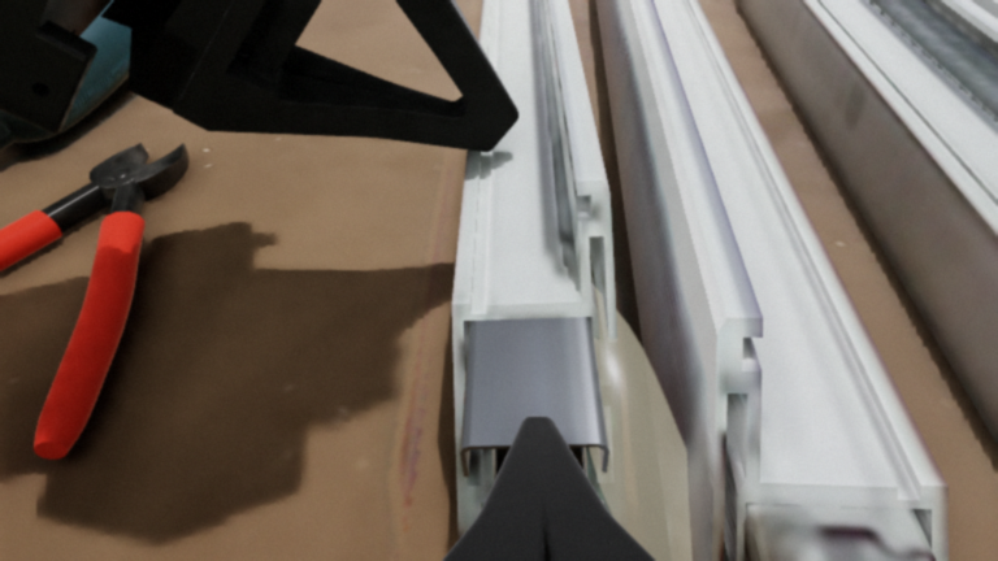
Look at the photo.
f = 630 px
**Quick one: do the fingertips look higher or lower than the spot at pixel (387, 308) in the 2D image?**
lower

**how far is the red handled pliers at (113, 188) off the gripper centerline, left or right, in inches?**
left by 5.8 in

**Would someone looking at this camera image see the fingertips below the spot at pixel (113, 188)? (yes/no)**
yes

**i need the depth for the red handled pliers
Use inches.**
roughly 8.9 in

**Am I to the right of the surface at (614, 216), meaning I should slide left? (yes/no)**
no

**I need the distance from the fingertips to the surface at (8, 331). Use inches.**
roughly 6.6 in

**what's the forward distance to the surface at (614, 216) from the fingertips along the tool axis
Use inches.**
roughly 4.6 in

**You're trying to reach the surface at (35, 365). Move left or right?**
left

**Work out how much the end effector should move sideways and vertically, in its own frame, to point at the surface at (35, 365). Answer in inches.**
left by 5.3 in, down by 1.1 in

